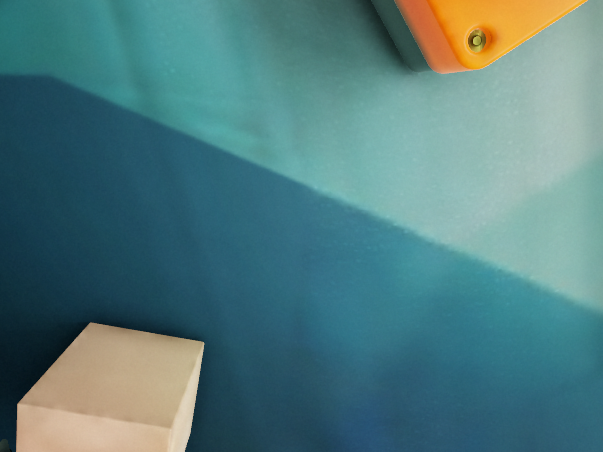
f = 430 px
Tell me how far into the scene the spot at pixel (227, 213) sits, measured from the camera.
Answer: 20.6 centimetres
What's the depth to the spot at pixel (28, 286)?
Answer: 21.7 centimetres
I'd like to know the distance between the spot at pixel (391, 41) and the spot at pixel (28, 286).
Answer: 20.8 centimetres
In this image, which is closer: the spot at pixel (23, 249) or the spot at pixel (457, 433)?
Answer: The spot at pixel (23, 249)
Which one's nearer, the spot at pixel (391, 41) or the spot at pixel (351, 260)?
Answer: The spot at pixel (391, 41)
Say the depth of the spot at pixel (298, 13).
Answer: 18.0 centimetres
